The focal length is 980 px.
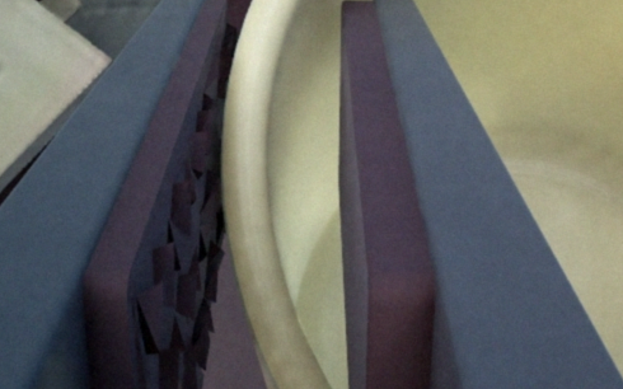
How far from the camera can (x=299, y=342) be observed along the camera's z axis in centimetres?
7.0

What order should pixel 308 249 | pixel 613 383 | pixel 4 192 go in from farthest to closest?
pixel 4 192
pixel 308 249
pixel 613 383

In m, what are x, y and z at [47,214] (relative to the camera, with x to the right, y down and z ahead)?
(-0.013, 0.001, 0.048)

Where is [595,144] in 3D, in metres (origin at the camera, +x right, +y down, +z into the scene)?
(0.048, -0.009, 0.165)

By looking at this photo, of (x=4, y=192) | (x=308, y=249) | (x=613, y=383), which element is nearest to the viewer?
(x=613, y=383)

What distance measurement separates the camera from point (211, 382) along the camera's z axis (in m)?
0.268

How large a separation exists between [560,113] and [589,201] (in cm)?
1.8

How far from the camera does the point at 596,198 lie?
168mm

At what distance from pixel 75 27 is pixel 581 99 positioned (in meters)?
0.151

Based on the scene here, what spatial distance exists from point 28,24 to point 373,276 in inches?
8.54

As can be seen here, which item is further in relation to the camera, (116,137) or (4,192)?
(4,192)

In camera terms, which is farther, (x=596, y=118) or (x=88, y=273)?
(x=596, y=118)

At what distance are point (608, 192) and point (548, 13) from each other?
4.9 centimetres

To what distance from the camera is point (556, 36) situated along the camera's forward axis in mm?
136

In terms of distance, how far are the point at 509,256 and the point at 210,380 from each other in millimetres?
232

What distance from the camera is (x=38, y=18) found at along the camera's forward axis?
244mm

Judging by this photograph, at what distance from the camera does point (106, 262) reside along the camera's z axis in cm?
4.5

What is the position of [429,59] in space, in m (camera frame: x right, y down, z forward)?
(0.009, -0.010, 0.072)

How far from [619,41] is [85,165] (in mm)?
100

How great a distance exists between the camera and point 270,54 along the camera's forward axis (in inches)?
3.05

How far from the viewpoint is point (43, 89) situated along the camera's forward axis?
0.238 metres

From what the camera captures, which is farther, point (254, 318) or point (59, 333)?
point (254, 318)

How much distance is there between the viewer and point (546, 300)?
0.134 feet
